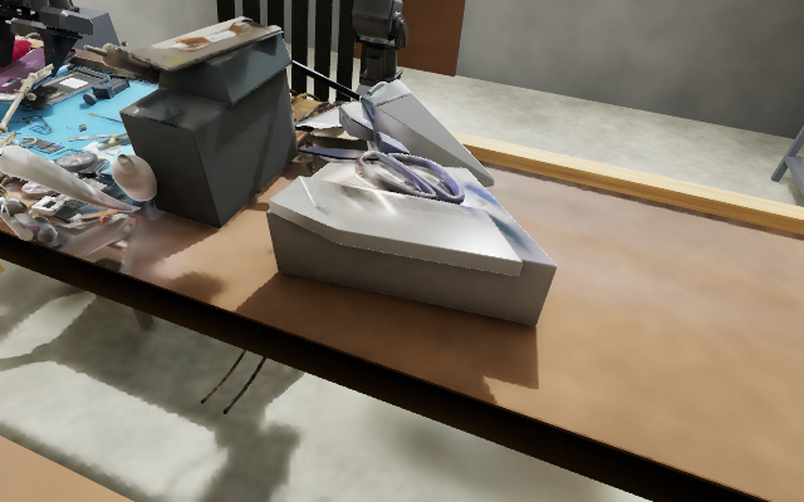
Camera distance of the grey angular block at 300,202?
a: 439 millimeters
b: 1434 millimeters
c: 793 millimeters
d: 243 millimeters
a
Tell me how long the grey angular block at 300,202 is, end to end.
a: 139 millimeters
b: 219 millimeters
b
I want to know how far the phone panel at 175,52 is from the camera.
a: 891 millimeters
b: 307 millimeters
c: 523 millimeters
c
